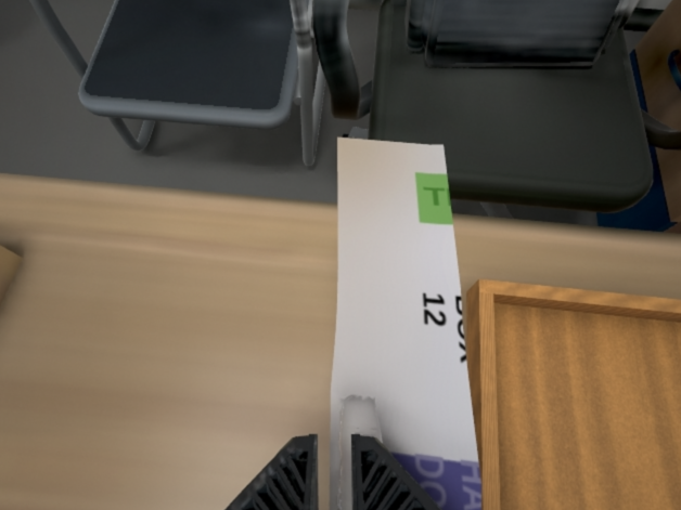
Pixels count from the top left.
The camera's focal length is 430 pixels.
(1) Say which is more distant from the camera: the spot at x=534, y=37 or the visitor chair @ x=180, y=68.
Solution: The visitor chair @ x=180, y=68
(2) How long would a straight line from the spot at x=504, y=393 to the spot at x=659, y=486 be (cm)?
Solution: 8.7 cm
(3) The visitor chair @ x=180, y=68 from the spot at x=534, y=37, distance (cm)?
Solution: 66.2 cm
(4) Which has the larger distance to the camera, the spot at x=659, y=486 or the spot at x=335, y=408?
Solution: The spot at x=659, y=486
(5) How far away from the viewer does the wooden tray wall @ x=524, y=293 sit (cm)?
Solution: 24.5 cm
